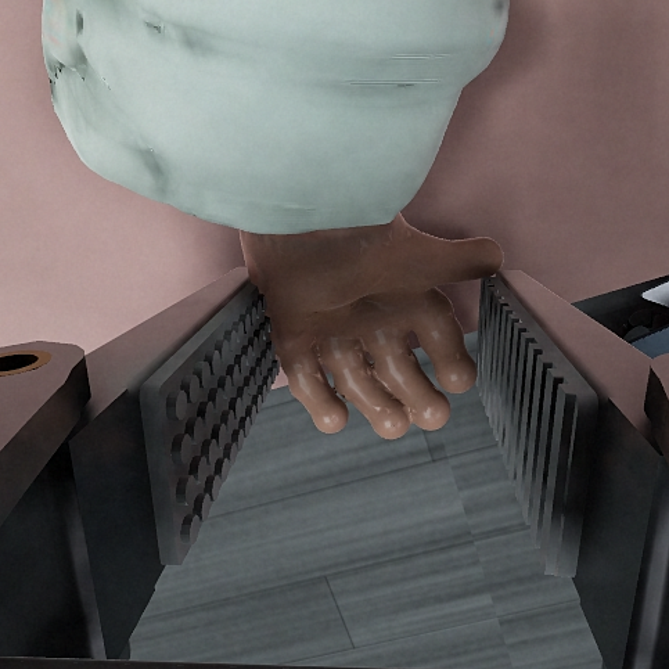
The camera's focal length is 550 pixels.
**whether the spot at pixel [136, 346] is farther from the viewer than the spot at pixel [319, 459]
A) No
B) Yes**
A

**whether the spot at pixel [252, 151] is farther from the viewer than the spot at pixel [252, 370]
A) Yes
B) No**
B

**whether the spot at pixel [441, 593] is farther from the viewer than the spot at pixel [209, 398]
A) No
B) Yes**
B

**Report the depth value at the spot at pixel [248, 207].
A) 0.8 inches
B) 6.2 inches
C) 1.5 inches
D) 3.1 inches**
D

